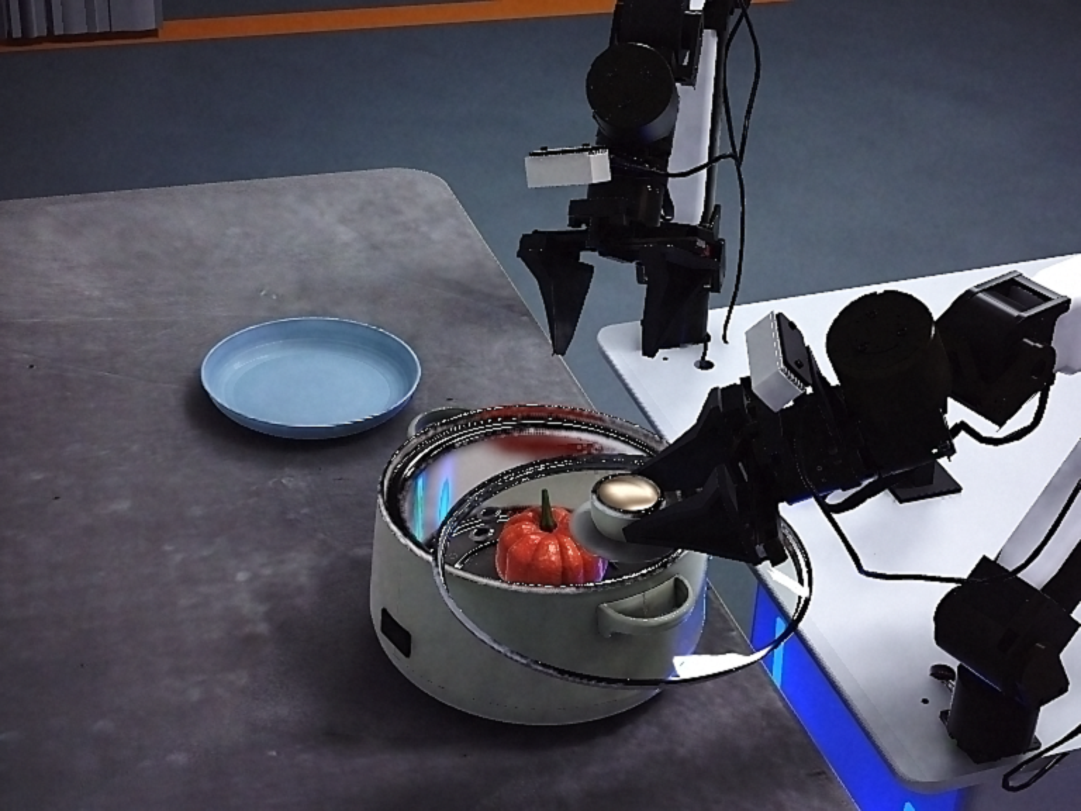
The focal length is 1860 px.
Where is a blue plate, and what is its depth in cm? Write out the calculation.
Pixel: (352, 389)
Opposite edges: (201, 378), (419, 378)
Span in pixels = 419 - 201 = 218 px
Real span ≈ 19.5 cm
Distance from the camera = focal length * real span / span in pixels = 1860 * 19.5 / 218 = 166.4 cm
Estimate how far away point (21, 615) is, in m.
1.404
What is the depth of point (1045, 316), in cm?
109.5
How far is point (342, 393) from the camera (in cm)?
169.6
